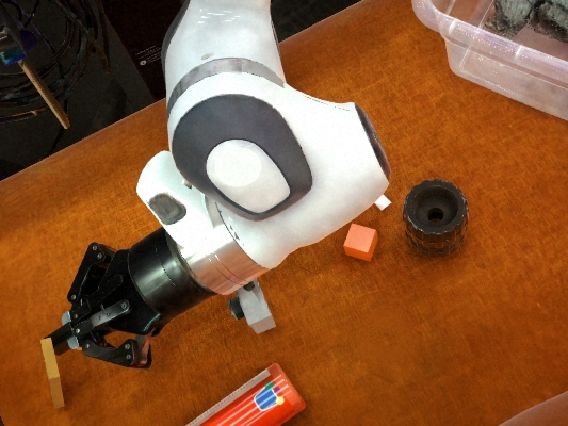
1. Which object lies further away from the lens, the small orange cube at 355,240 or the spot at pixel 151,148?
the spot at pixel 151,148
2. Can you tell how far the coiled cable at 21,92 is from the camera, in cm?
84.2 centimetres
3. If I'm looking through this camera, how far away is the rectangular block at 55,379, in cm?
72.3 centimetres
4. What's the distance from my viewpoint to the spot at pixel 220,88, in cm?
57.0 centimetres
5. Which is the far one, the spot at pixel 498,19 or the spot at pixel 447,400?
the spot at pixel 498,19
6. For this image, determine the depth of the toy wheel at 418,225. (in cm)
75.2 centimetres
